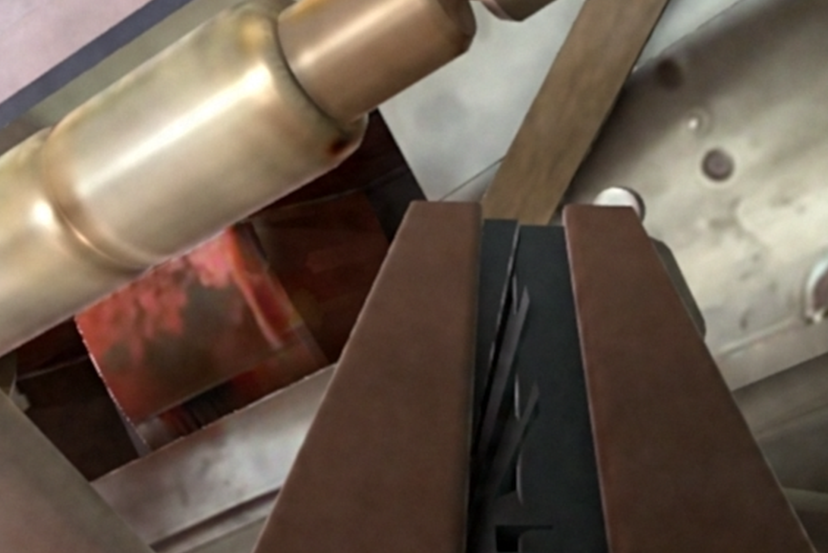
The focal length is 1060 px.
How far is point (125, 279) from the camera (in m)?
0.230
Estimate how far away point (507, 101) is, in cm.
35.8
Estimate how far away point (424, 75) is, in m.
0.204
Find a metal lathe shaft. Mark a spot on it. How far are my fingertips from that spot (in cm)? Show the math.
Where the fingertips would meet: pixel (517, 402), depth: about 6.8 cm
Metal lathe shaft: pixel (283, 77), depth: about 19.7 cm
Forward = object depth - fingertip depth = 19.7 - 6.8 = 12.9 cm
Right of the fingertips: about -4.5 cm
Down from the fingertips: about -4.6 cm
Distance = sqrt(forward^2 + right^2 + down^2) = sqrt(12.9^2 + (-4.5)^2 + (-4.6)^2) = 14.4 cm
